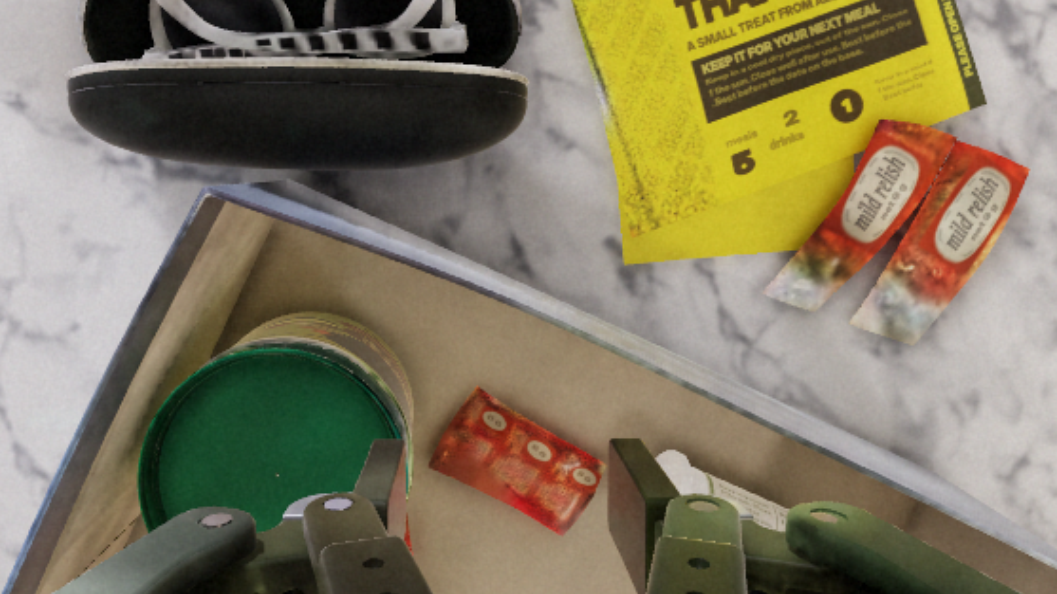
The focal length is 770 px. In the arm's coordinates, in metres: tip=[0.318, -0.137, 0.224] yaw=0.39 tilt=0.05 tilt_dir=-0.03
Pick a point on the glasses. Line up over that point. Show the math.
Glasses: pixel (401, 10)
Where the gripper would land: (472, 346)
Error right in the picture ≈ -0.027 m
Error up in the picture ≈ 0.136 m
Picture right, in the arm's axes = (cos(yaw), sin(yaw)) = (cos(0.39), sin(0.39)) = (0.925, 0.380)
Picture up, in the arm's axes = (-sin(yaw), cos(yaw)) = (-0.380, 0.925)
Move = error right × picture right + error up × picture up = -0.027 × (0.925, 0.380) + 0.136 × (-0.380, 0.925) = (-0.077, 0.116) m
Goal = tip + move = (0.318, -0.137) + (-0.077, 0.116) = (0.241, -0.021) m
Distance to move = √((-0.077)² + 0.116²) = 0.139 m
Lined up before the move (within 0.02 m)? 0.139 ≥ 0.02, so no
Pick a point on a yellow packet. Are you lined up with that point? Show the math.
Yellow packet: pixel (797, 198)
Where the gripper would land: (472, 346)
Error right in the picture ≈ 0.138 m
Error up in the picture ≈ 0.061 m
Picture right, in the arm's axes = (cos(yaw), sin(yaw)) = (cos(0.39), sin(0.39)) = (0.925, 0.380)
Picture up, in the arm's axes = (-sin(yaw), cos(yaw)) = (-0.380, 0.925)
Move = error right × picture right + error up × picture up = 0.138 × (0.925, 0.380) + 0.061 × (-0.380, 0.925) = (0.104, 0.109) m
Goal = tip + move = (0.318, -0.137) + (0.104, 0.109) = (0.422, -0.028) m
Distance to move = √(0.104² + 0.109²) = 0.151 m
Lined up (within 0.02 m)? 0.151 ≥ 0.02, so no
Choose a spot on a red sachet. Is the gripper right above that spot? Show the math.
Red sachet: pixel (909, 169)
Where the gripper would land: (472, 346)
Error right in the picture ≈ 0.182 m
Error up in the picture ≈ 0.073 m
Picture right, in the arm's axes = (cos(yaw), sin(yaw)) = (cos(0.39), sin(0.39)) = (0.925, 0.380)
Picture up, in the arm's axes = (-sin(yaw), cos(yaw)) = (-0.380, 0.925)
Move = error right × picture right + error up × picture up = 0.182 × (0.925, 0.380) + 0.073 × (-0.380, 0.925) = (0.141, 0.137) m
Goal = tip + move = (0.318, -0.137) + (0.141, 0.137) = (0.459, 0.000) m
Distance to move = √(0.141² + 0.137²) = 0.197 m
Lined up (within 0.02 m)? 0.197 ≥ 0.02, so no
